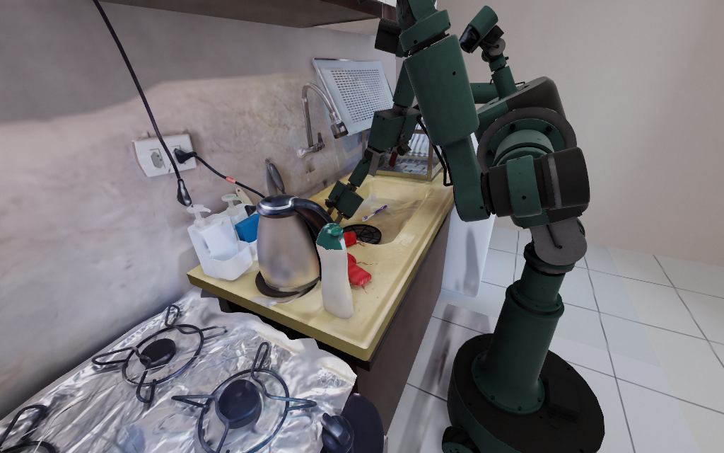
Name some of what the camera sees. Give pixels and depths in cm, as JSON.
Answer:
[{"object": "white cleaner bottle", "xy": [331, 253], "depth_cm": 50.8}, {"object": "steel kettle", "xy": [293, 268], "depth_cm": 60.9}, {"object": "white soap dispenser", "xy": [220, 257], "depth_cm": 69.7}, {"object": "white slotted panel", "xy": [336, 99], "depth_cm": 108.6}, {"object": "pan support", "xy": [196, 354], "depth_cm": 56.4}]

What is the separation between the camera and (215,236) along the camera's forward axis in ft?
2.22

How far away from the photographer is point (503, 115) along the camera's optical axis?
525mm

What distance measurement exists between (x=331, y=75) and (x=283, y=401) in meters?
1.08

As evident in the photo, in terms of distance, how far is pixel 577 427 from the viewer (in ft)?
3.02

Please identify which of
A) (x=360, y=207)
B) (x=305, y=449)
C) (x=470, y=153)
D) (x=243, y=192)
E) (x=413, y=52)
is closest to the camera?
(x=413, y=52)

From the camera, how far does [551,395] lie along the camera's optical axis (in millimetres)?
973

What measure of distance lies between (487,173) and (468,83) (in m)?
0.13

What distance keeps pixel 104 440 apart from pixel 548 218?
3.055ft

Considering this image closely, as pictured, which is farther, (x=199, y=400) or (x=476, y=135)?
(x=476, y=135)

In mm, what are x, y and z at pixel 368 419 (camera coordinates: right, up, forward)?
(12, -330, 481)

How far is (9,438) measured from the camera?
1.489 ft

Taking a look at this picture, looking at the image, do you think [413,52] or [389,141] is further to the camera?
[389,141]

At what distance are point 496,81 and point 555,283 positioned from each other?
55.7 centimetres

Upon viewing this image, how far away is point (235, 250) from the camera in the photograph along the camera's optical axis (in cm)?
74.1

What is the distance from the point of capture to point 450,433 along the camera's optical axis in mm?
1036

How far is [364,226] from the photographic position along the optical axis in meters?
1.12

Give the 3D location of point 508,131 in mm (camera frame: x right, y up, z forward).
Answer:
(274, 178, 526)
